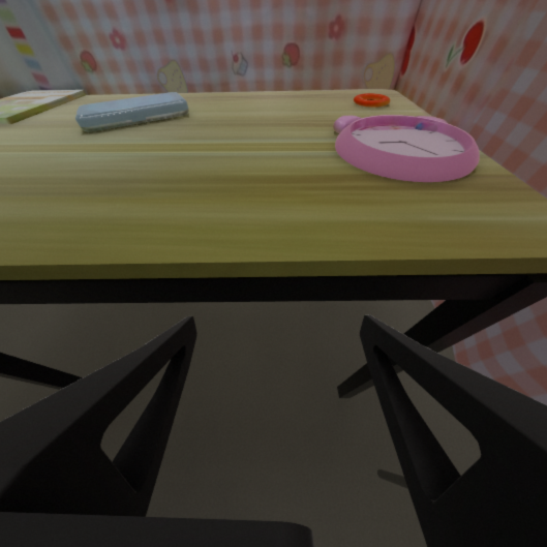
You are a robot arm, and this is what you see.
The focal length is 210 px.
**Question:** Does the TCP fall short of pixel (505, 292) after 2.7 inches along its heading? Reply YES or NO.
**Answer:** YES

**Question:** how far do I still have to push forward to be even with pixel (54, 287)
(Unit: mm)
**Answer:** About 83 millimetres.

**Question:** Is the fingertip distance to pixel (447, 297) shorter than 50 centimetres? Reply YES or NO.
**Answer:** YES

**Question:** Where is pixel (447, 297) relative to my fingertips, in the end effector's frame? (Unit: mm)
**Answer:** Shift 180 millimetres right, 52 millimetres down and 96 millimetres forward.

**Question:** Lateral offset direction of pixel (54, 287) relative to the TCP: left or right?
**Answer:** Left, that's it.

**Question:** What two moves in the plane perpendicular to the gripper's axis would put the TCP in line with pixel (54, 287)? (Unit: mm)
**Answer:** Shift 218 millimetres left and 37 millimetres down.

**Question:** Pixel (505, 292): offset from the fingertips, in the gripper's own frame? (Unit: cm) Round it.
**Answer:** In the end effector's frame, the offset from the fingertips to pixel (505, 292) is 23 centimetres right, 4 centimetres down and 9 centimetres forward.

